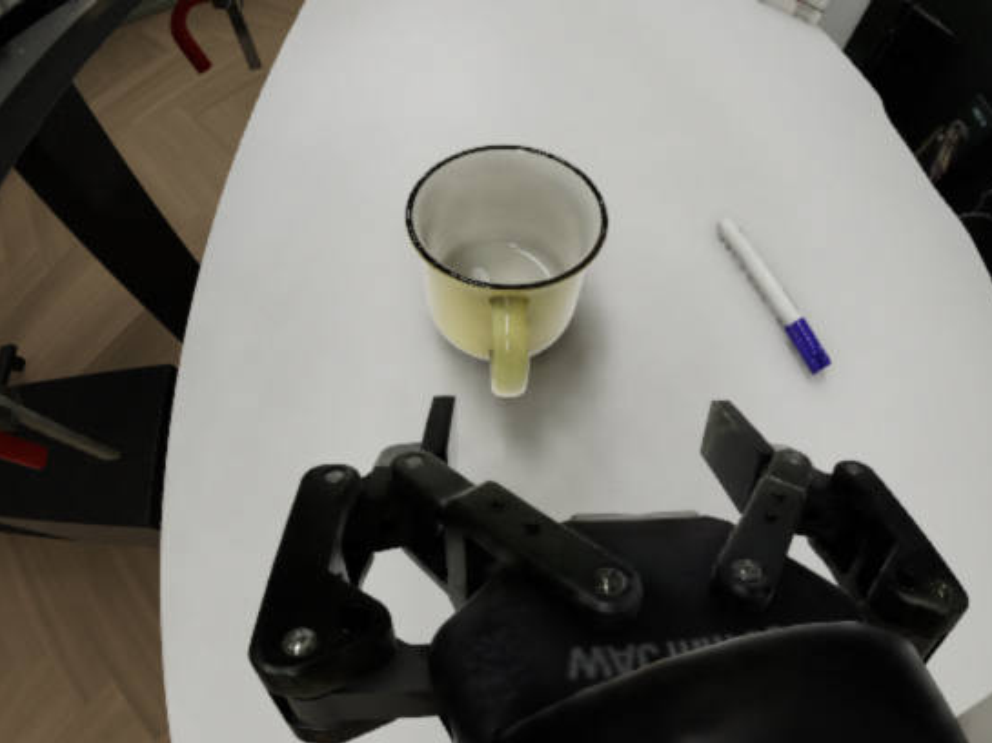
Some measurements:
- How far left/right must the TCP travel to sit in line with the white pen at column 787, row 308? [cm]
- Probably 17.2 cm to the right.
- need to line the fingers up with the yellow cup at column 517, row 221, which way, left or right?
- From what I can see, left.
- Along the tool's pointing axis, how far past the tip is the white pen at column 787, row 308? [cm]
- About 14.1 cm, forward only.
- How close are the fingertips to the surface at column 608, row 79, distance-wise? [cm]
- I estimate 40.1 cm.
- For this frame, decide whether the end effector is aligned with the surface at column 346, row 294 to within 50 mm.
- No.
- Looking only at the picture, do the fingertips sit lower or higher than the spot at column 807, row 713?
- The fingertips are higher in the picture.
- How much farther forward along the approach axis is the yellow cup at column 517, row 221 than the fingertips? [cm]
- Still 15.3 cm.
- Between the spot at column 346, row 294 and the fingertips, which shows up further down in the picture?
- In the picture, the fingertips appear further down.
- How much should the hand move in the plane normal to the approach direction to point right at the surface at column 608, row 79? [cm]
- Move 8.1 cm to the right and 18.8 cm up.
